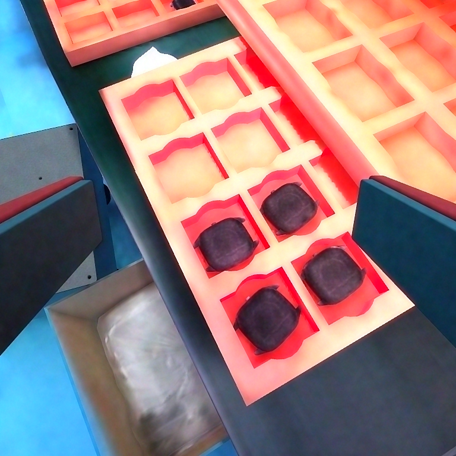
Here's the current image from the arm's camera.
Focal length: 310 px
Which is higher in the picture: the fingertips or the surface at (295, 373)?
The fingertips.

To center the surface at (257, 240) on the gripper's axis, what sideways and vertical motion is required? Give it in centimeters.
Right 3.0 cm, down 8.4 cm.

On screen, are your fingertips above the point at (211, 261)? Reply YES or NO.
YES.

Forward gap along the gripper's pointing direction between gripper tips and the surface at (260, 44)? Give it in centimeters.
Approx. 26.4 cm.

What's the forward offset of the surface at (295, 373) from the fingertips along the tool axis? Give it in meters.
Approx. 0.070 m.

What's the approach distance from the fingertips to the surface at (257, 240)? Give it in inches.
Approx. 5.8 in.

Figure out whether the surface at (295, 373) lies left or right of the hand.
Right.

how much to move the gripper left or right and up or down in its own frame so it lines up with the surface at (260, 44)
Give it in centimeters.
Right 3.8 cm, up 8.7 cm.

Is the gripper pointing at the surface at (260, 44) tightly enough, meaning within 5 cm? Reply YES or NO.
NO.

